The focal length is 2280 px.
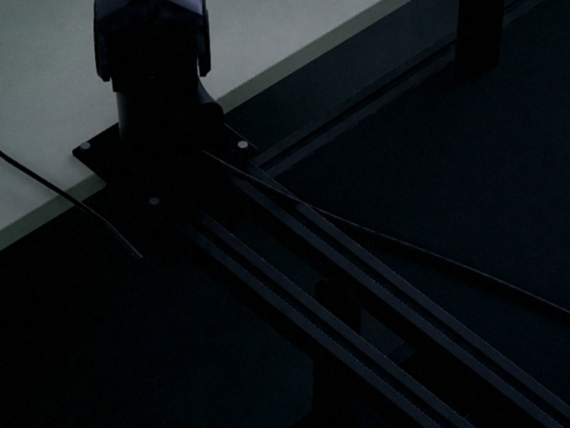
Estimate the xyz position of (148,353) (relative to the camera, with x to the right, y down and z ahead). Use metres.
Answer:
(-0.171, 0.175, 2.857)

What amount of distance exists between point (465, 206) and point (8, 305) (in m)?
1.029

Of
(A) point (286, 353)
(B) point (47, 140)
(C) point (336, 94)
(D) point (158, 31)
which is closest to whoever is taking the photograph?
(D) point (158, 31)

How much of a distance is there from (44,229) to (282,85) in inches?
16.60

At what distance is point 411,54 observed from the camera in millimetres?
3248

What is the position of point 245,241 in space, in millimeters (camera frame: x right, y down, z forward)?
(-52, 37, 2991)

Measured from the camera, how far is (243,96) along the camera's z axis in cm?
211.2

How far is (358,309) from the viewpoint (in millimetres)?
2030

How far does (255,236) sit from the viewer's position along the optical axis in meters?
2.998

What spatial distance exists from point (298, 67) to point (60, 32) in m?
0.227

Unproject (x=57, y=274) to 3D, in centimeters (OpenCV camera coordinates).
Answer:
(-29.4, 7.9, 294.8)

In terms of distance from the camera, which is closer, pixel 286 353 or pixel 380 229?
pixel 380 229

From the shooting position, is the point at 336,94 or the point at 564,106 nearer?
the point at 564,106

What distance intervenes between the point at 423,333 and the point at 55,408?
992 millimetres

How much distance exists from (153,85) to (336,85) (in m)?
1.274

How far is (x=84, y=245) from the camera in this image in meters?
2.985

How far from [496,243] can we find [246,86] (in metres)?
0.285

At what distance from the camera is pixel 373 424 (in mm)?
2531

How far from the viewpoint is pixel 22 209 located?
6.516 ft

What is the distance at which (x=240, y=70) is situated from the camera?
2.112 meters

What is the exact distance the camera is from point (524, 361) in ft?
6.245

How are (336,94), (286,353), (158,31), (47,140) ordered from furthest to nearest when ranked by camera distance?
(336,94) > (286,353) > (47,140) > (158,31)

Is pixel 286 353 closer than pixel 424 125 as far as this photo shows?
No
